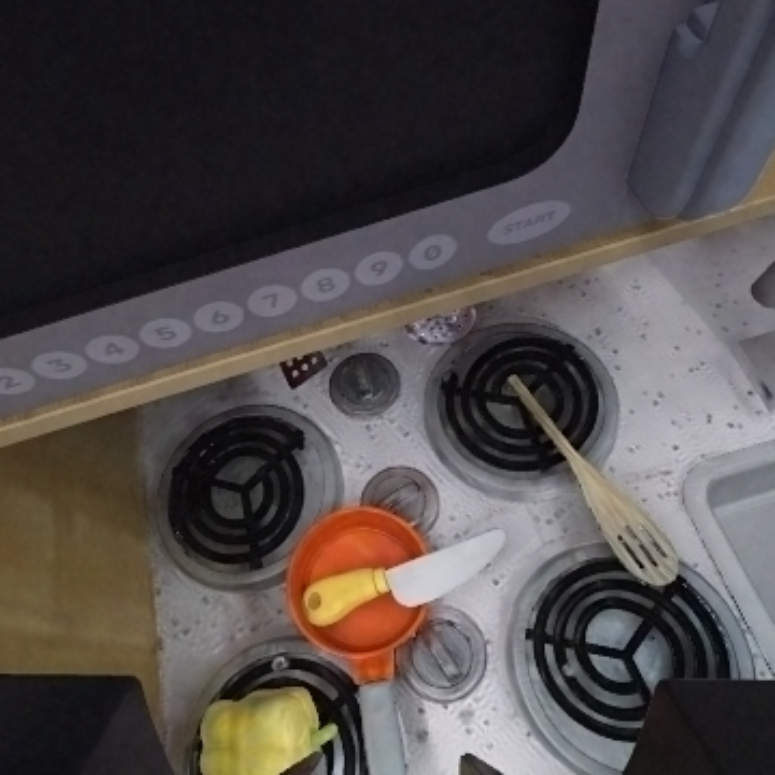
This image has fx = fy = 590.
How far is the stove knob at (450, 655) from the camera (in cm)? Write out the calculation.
Real size ≈ 3.7 cm
Endpoints: (411, 655), (473, 655)
Size in the image = 473 - 411 = 62 px
Depth = focal length × real size / size in the image = 590 × 3.7 / 62 = 35.2 cm
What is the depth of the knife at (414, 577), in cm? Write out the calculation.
Real size ≈ 12.0 cm
Endpoints: (304, 610), (496, 554)
Size in the image = √((496 - 304)² + (610 - 554)²) = 200 px
Depth = focal length × real size / size in the image = 590 × 12.0 / 200 = 35.4 cm
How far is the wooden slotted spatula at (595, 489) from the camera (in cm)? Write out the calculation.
Real size ≈ 15.6 cm
Endpoints: (507, 379), (670, 583)
Size in the image = √((670 - 507)² + (583 - 379)²) = 261 px
Depth = focal length × real size / size in the image = 590 × 15.6 / 261 = 35.3 cm
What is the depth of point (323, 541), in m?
0.390
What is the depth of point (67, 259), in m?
0.148
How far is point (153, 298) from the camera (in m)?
0.158
